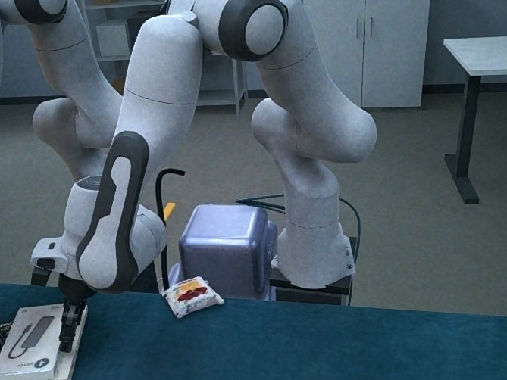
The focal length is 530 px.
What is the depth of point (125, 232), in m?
0.774
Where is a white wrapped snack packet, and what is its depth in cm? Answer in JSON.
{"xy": [190, 299], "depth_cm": 109.7}
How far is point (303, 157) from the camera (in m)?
1.056
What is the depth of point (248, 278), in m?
1.316
